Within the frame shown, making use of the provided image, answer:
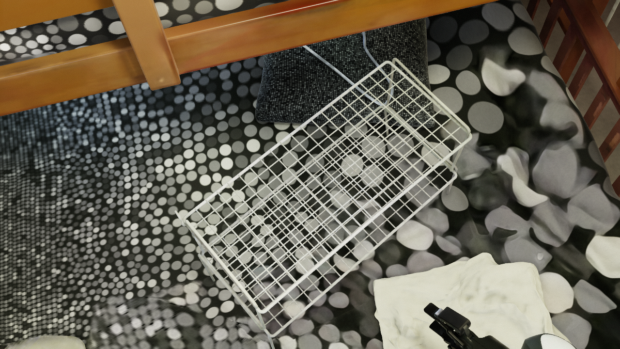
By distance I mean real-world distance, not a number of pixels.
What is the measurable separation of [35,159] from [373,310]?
3.099 feet

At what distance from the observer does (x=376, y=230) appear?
169.0 cm

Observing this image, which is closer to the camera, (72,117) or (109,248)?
(109,248)

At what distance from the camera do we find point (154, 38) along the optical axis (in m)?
1.021

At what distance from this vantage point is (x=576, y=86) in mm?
1923

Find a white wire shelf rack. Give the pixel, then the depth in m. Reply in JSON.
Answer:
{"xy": [454, 178], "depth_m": 1.575}

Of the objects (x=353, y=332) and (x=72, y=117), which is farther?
(x=72, y=117)

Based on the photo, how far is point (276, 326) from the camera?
1612mm

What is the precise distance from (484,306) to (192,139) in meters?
0.837

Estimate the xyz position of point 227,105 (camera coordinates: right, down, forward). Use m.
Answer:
(-0.220, -0.185, 1.877)

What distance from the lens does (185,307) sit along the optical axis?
1640 millimetres

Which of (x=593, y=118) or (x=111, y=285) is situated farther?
(x=593, y=118)

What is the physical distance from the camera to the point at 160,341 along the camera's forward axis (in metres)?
1.602

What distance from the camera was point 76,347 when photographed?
5.150ft

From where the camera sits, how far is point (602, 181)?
5.479 ft

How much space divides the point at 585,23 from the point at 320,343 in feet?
3.400

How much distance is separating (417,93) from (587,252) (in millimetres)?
548

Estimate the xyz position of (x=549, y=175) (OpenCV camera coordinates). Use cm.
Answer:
(58.0, 0.2, 170.1)
